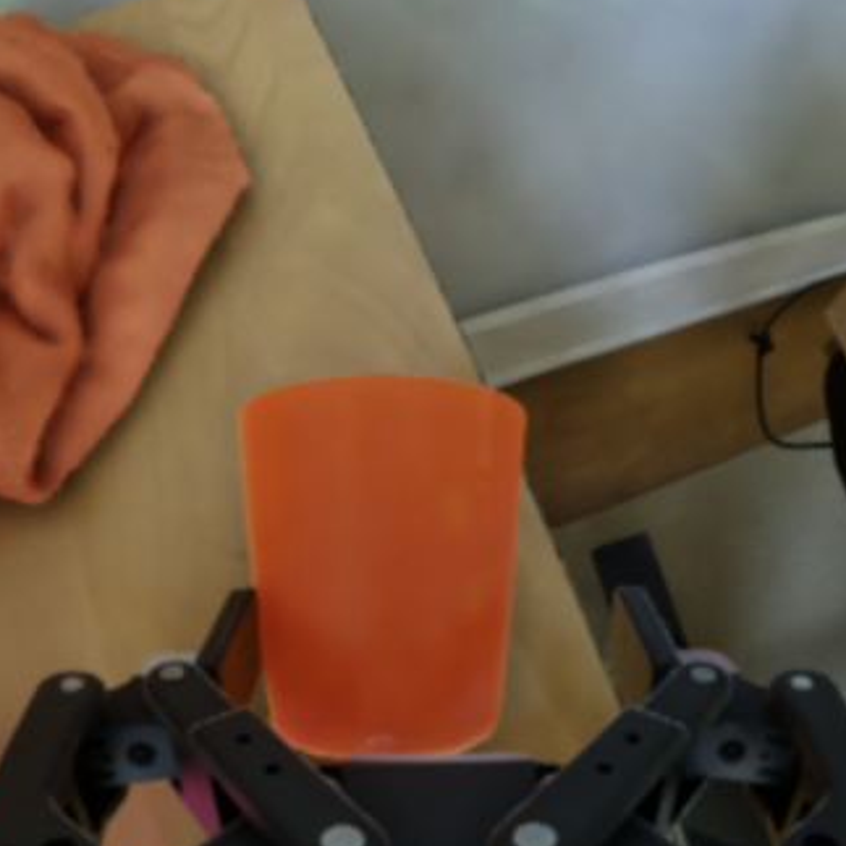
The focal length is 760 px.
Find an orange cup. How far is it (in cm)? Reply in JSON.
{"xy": [336, 493], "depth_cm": 16.3}
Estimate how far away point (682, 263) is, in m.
0.973
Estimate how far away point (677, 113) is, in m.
0.670
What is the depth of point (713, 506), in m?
1.032
